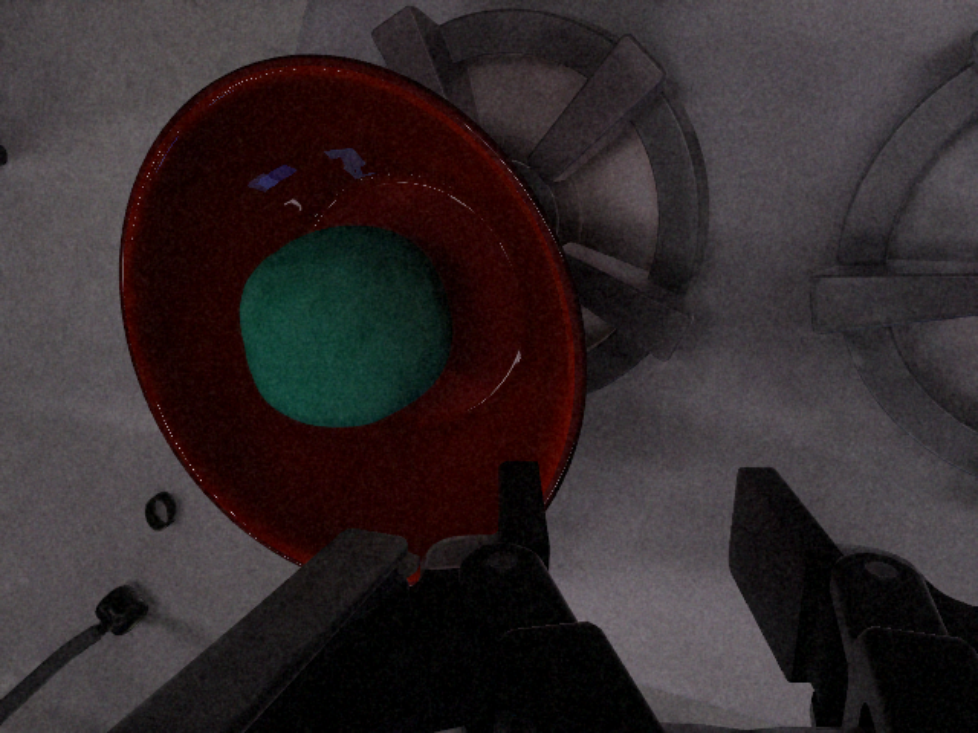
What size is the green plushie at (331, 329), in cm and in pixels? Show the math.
Physical size ≈ 6.4 cm
Opposite edges: (243, 352), (449, 300)
Apparent size = √((449 - 243)² + (352 - 300)²) = 212 px
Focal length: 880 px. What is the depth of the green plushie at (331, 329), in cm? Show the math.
Depth = focal length · physical size / apparent size = 880 · 6.4 / 212 = 26.6 cm
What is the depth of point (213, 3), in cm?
83.9
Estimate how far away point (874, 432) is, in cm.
27.5
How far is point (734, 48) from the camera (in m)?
0.260
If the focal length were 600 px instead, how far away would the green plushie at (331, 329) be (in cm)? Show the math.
Depth = focal length · physical size / apparent size = 600 · 6.4 / 212 = 18.1 cm
